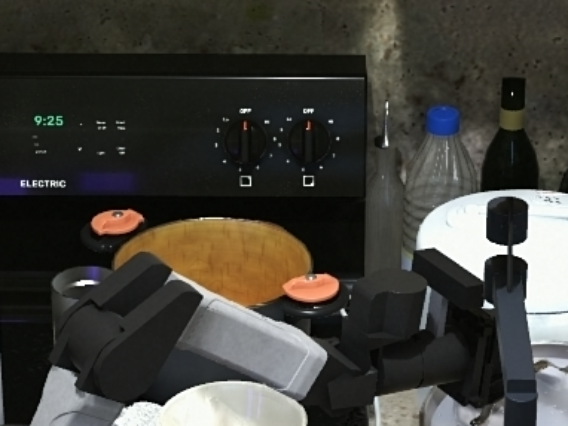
From where the picture was taken, the dark glass bottle at column 513, row 167 is about 11.0 feet away.
From the viewpoint, the point at column 97, row 20 is farther than the point at column 176, row 303 by approximately 2.6 feet.
From the lens, the point at column 197, row 124 is about 10.8 feet away.
The estimated depth of the point at column 167, row 78 from the camera is 10.8 feet.
The z-distance from the camera to the point at column 249, row 14 is 11.0 feet.
Along the camera's viewing axis, the point at column 271, row 207 is 11.0 feet out.
